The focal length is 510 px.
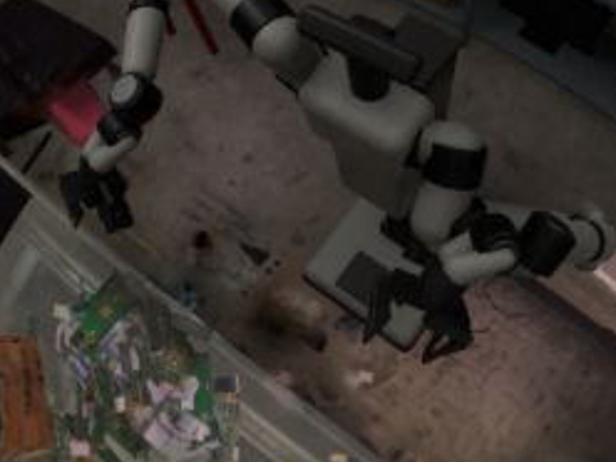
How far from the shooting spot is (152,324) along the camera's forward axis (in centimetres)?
110.9

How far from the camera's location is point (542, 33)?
78.71 inches

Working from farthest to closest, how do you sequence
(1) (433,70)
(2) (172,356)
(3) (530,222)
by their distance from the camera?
(2) (172,356), (1) (433,70), (3) (530,222)

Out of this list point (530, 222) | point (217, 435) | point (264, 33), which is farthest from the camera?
point (217, 435)

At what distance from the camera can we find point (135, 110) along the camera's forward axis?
26.97 inches

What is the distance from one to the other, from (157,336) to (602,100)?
194.7 centimetres

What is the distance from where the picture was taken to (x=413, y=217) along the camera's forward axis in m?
0.785

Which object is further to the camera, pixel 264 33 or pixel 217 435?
pixel 217 435

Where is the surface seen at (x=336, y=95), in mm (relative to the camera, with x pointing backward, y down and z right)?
(-741, -203, 41)

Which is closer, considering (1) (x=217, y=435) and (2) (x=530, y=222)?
(2) (x=530, y=222)

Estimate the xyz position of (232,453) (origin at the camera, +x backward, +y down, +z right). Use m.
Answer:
(-0.993, 0.468, -0.165)

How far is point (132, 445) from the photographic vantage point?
1.031 metres

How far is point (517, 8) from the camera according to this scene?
6.434ft

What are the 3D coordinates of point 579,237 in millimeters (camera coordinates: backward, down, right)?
(-581, -4, 343)

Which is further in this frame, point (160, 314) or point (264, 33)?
point (160, 314)

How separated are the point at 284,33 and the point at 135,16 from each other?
23.5 cm

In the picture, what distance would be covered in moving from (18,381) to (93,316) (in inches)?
9.51

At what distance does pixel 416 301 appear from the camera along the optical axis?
0.570 m

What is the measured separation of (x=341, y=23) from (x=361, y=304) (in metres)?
1.224

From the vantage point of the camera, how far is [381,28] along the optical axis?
0.613m

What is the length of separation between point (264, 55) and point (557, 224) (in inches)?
17.78

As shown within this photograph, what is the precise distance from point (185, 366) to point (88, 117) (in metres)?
1.470

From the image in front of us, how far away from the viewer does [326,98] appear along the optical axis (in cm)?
74.5
